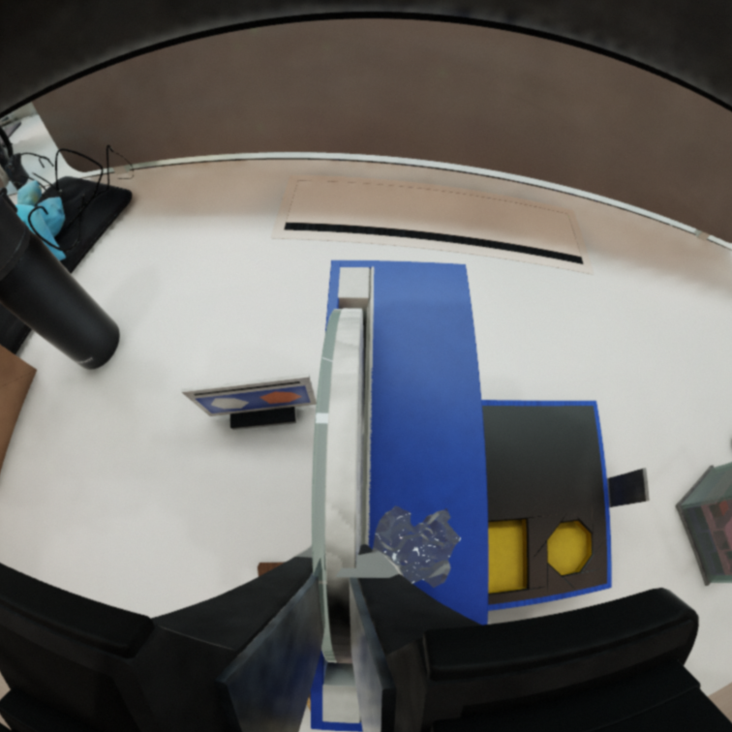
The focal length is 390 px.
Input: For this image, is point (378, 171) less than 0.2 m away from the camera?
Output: No.
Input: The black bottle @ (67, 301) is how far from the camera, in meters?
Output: Looks like 0.27 m.
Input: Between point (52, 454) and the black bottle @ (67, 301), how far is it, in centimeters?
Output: Roughly 17 cm in a straight line.
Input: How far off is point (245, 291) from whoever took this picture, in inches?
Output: 15 in, roughly.
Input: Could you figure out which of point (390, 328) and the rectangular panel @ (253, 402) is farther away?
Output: the rectangular panel @ (253, 402)
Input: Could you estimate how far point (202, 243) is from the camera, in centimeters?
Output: I'd estimate 42 cm.
